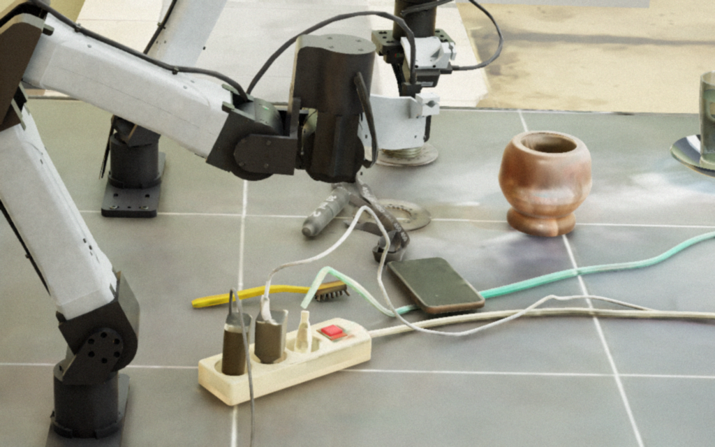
Query: Looking at this photo, what's the depth of the green cord at pixel [667, 253]?
a) 1.26 m b) 2.13 m
Result: b
Query: Please tell me the depth of the grey cable at pixel [239, 306] as seen from the camera.
a) 3.53 m b) 1.69 m c) 0.81 m
Result: b
Query: Which one is less deep in the scene, the brown pot at pixel [557, 183] or the thin white cable at pixel [341, 239]?
a) the thin white cable b) the brown pot
Result: a
Query: how far the brown pot at pixel [557, 183] from the flat black slab at pixel [440, 290]
a) 0.11 m b) 0.05 m c) 0.24 m
Result: c
